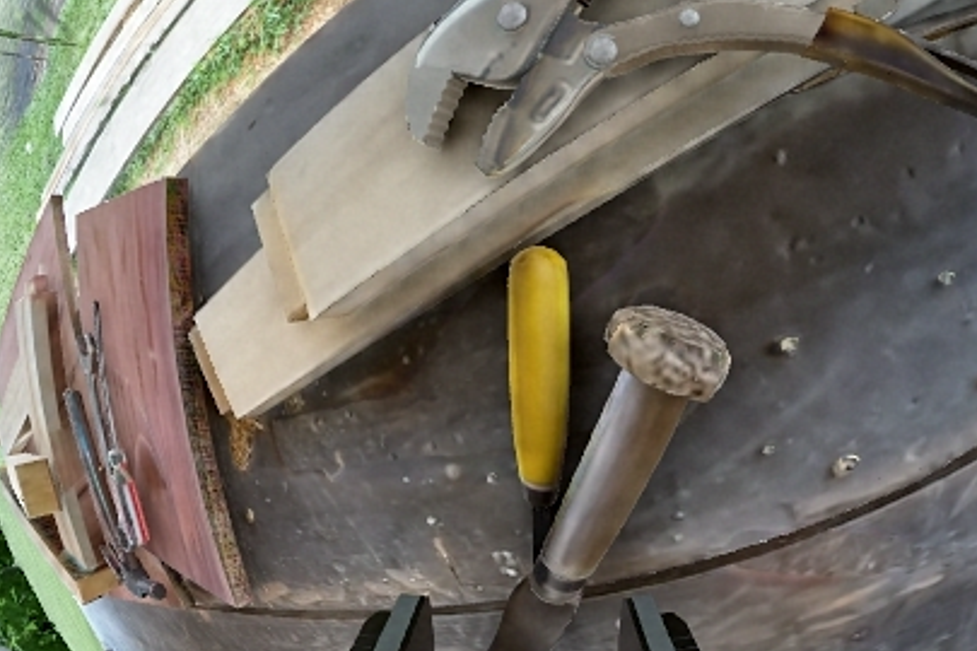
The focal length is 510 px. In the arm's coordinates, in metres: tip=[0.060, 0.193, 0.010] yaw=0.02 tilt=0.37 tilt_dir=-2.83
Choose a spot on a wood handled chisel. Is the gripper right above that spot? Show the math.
Wood handled chisel: at (633, 449)
Going straight down, the gripper lands at: (609, 481)
Gap right in the image ≈ 0.008 m
Gap up in the image ≈ 0.016 m
Image right, in the arm's axes = (cos(yaw), sin(yaw)) = (cos(0.02), sin(0.02)) = (1.000, 0.020)
Image up, in the arm's axes = (-sin(yaw), cos(yaw)) = (-0.020, 1.000)
Move = gap right · image right + gap up · image up = 0.008 · (1.000, 0.020) + 0.016 · (-0.020, 1.000) = (0.008, 0.016) m
Goal = tip + move = (0.060, 0.193) + (0.008, 0.016) = (0.068, 0.209) m
Distance to move = √(0.008² + 0.016²) = 0.018 m
Lined up (within 0.02 m)? 0.018 < 0.02, so yes
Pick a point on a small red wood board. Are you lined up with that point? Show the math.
Small red wood board: at (150, 406)
Going straight down, the gripper lands at: (609, 481)
Gap right in the image ≈ -0.362 m
Gap up in the image ≈ -0.033 m (as if seen from straight overhead; perspective puts the point's pixel above the landing spot)
Image right, in the arm's axes = (cos(yaw), sin(yaw)) = (cos(0.02), sin(0.02)) = (1.000, 0.020)
Image up, in the arm's axes = (-sin(yaw), cos(yaw)) = (-0.020, 1.000)
Move = gap right · image right + gap up · image up = -0.362 · (1.000, 0.020) + (-0.033) · (-0.020, 1.000) = (-0.361, -0.040) m
Goal = tip + move = (0.060, 0.193) + (-0.361, -0.040) = (-0.301, 0.153) m
Distance to move = √((-0.361)² + (-0.040)²) = 0.363 m
Lined up (within 0.02 m)? 0.363 ≥ 0.02, so no
